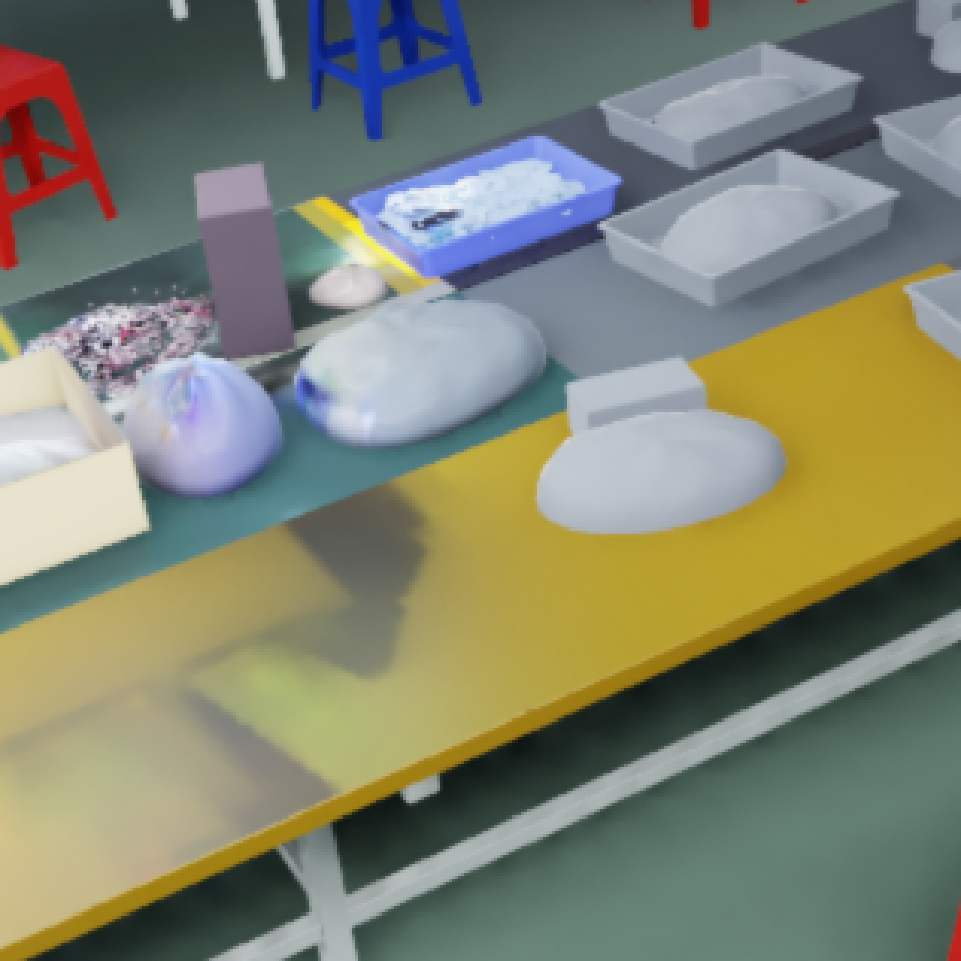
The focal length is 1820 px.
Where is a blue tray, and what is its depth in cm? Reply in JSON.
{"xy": [438, 262], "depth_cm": 265.7}
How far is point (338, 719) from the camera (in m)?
1.853
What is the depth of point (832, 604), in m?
3.037
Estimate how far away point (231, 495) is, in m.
2.254
